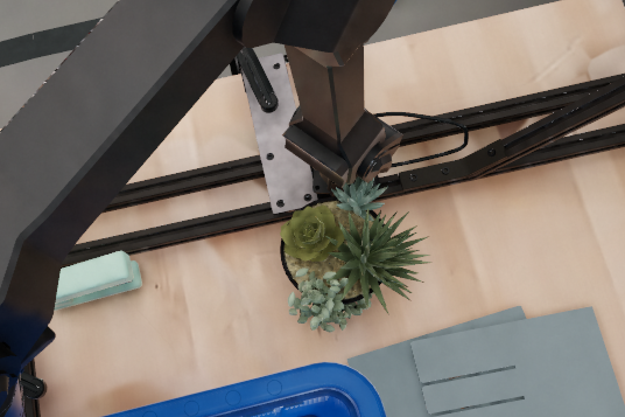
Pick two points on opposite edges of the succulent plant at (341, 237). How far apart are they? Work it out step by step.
True size ~ 11.3 cm
Opposite edges: (324, 198), (370, 300)
Apparent size = sqrt((370 - 324)**2 + (300 - 198)**2) = 112 px
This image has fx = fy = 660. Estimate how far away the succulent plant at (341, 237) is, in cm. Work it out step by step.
Depth = focal length * true size / apparent size = 660 * 11.3 / 112 = 66.6 cm
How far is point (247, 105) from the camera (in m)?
0.766
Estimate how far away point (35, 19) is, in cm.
174.7
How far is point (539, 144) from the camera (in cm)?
66.1
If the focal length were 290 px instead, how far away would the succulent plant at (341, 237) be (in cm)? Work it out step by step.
Depth = focal length * true size / apparent size = 290 * 11.3 / 112 = 29.3 cm
